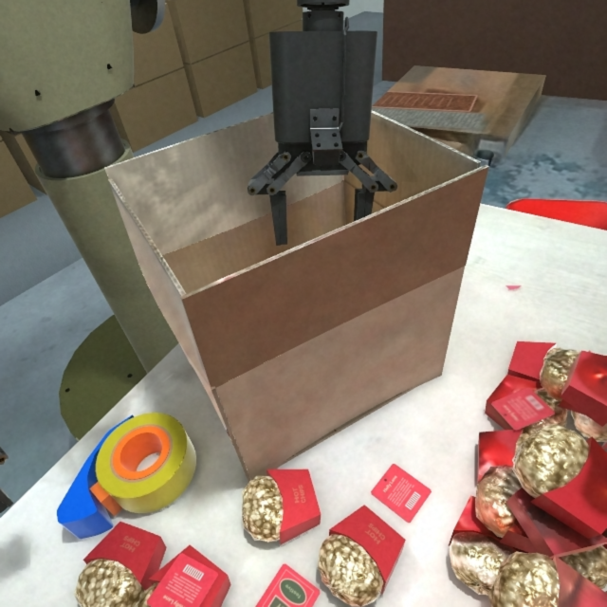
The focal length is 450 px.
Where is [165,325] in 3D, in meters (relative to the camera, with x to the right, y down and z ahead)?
(-0.294, 0.047, 0.964)

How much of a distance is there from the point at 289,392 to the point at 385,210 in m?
0.227

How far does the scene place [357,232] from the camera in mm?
391

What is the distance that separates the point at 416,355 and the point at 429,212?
0.762 feet

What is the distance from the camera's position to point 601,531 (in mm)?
380

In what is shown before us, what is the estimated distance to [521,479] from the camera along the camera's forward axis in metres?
0.424

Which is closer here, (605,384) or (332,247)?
(332,247)

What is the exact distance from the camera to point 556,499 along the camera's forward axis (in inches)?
15.51

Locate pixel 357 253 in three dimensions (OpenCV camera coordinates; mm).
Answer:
(48, -45, 410)

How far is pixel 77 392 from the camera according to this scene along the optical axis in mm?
1173

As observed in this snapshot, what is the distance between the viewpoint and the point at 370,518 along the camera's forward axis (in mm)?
504

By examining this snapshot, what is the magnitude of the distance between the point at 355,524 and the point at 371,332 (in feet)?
0.693

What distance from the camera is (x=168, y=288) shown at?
402mm

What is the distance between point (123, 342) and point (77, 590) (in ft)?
2.864

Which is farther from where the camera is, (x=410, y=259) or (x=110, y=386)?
(x=110, y=386)

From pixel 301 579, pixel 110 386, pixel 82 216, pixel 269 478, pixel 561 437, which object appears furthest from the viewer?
pixel 110 386

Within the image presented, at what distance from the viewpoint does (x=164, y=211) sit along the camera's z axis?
1.860 feet
